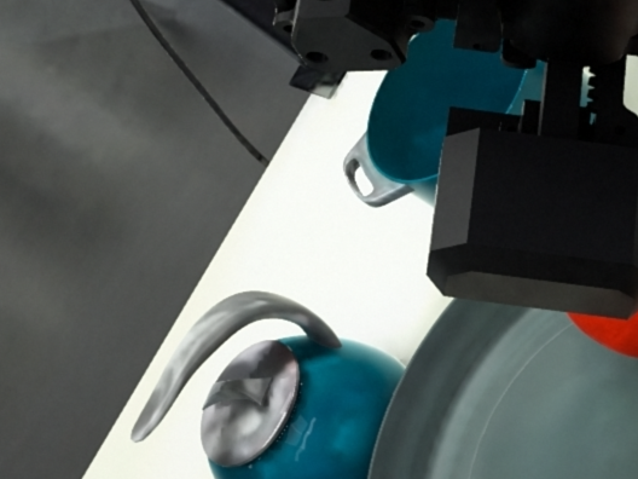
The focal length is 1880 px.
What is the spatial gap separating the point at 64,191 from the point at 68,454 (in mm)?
238

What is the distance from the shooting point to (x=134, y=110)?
1678 millimetres

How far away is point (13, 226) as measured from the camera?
1.652 meters

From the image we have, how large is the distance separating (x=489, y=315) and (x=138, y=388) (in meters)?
0.317

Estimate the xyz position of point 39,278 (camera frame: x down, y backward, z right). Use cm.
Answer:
(3.4, -167.2, -24.6)

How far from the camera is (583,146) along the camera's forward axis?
0.497m

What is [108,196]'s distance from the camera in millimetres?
1697

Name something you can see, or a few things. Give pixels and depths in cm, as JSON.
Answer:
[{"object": "teal kettle", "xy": [328, 439], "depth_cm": 95.1}]

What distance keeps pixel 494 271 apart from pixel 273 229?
69.3 cm

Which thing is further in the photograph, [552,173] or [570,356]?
[570,356]

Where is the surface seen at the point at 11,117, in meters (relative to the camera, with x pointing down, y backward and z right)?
(-0.105, -1.630, -0.264)

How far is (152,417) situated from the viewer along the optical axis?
0.947m

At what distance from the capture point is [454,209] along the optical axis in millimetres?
494

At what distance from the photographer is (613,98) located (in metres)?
0.516

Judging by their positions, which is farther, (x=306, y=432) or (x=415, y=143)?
(x=415, y=143)

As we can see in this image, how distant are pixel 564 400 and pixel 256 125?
0.870m

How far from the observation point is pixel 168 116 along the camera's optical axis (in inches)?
66.82

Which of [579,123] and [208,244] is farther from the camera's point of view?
[208,244]
